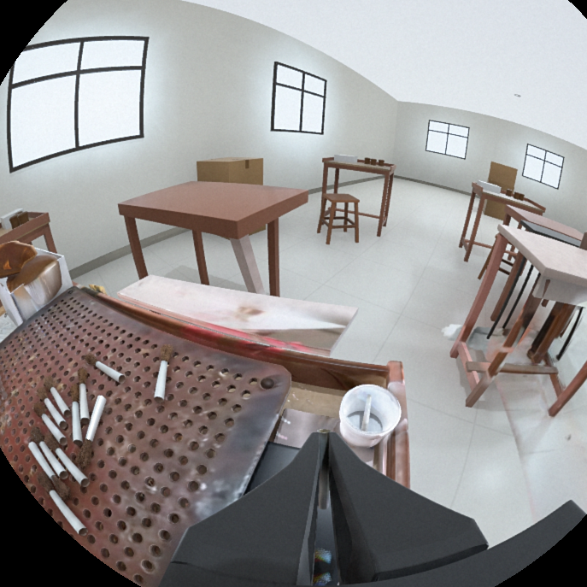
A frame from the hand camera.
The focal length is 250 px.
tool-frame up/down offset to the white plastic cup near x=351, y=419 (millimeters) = 62 down
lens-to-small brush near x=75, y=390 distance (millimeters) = 130
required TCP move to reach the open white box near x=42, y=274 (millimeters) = 408 left, 60 up, 123 forward
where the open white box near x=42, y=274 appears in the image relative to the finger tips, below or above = above
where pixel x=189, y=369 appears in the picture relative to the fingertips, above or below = above
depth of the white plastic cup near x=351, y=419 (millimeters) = 191
